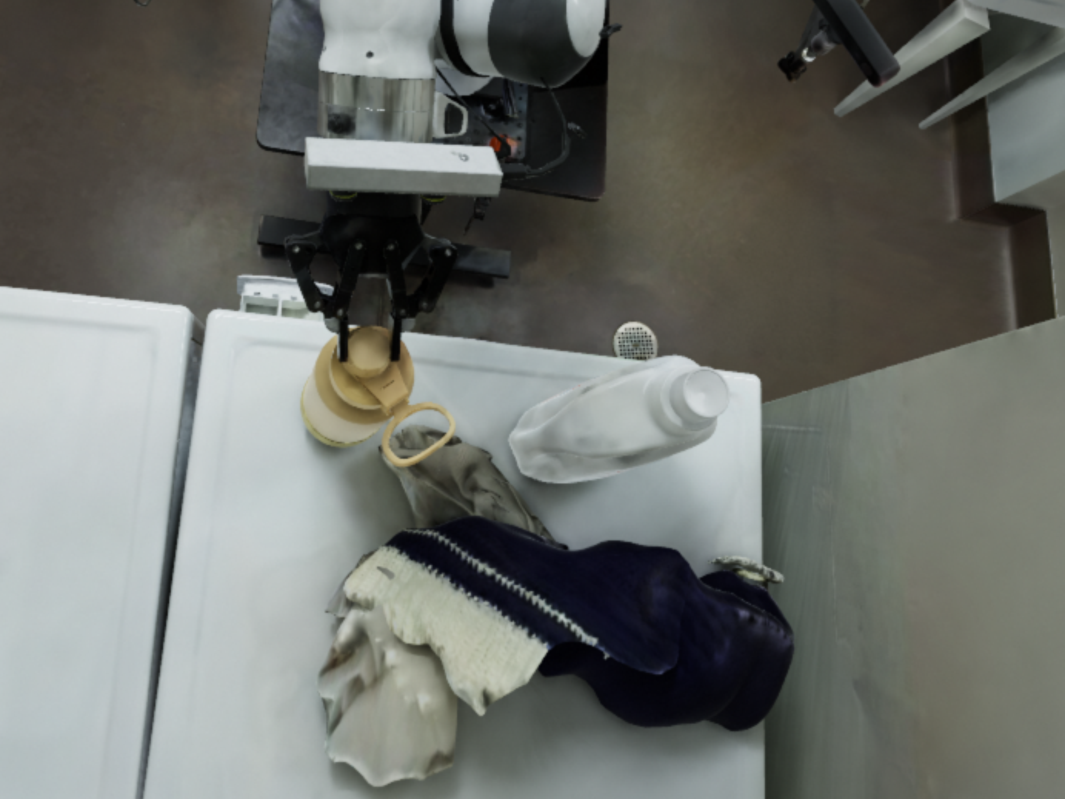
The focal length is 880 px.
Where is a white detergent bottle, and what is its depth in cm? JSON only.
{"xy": [582, 422], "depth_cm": 82.9}
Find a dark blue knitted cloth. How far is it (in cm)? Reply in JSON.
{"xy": [654, 633], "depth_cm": 89.5}
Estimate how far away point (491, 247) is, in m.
2.31
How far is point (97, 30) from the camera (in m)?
2.15
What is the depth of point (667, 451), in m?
0.84
